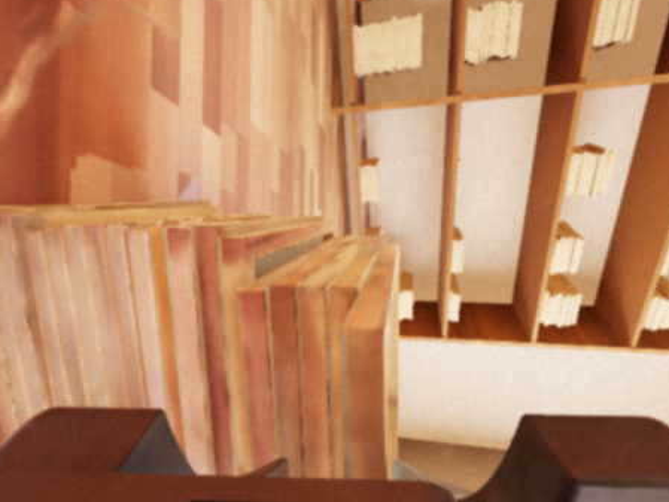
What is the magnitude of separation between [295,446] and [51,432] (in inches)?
5.32

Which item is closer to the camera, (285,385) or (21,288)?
(285,385)

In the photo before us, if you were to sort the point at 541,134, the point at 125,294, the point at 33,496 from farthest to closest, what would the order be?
the point at 541,134, the point at 125,294, the point at 33,496

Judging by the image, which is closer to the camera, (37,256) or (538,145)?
(37,256)

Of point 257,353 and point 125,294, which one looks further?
point 125,294

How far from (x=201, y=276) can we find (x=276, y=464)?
91 millimetres

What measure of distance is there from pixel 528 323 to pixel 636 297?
0.44m

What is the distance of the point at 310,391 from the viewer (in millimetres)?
156

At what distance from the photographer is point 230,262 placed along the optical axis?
0.16 meters

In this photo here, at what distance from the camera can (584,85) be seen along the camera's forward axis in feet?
4.13

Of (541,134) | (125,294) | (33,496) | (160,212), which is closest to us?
(33,496)

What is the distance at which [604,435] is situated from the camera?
0.04 metres

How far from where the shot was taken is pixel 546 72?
5.129 ft

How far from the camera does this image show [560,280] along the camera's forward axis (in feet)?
5.69

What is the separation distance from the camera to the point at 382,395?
107 millimetres

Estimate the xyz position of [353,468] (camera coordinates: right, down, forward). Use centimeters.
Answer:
(0.6, 7.2, 11.2)

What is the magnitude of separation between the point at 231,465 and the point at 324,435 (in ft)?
0.20

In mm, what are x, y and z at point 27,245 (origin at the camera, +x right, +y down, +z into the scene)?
(-174, -3, 191)

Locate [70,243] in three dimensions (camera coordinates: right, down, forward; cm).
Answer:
(-14.4, -0.4, 18.4)

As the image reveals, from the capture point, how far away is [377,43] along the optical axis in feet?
4.47

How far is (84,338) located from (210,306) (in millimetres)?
88

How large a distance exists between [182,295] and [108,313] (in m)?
0.05

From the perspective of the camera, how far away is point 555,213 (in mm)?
1444
